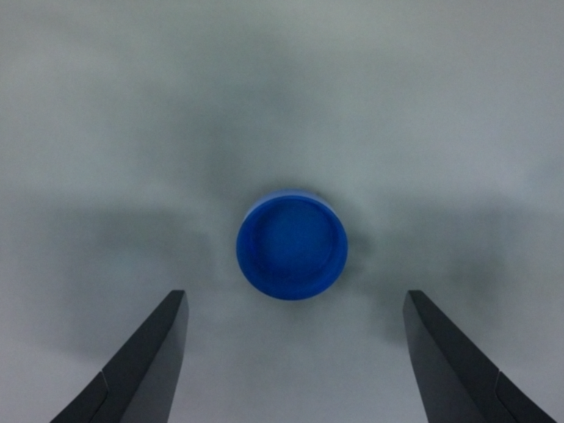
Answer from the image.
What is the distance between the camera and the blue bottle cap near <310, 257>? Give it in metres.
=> ~0.167 m
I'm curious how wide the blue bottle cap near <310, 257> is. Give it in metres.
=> ~0.040 m
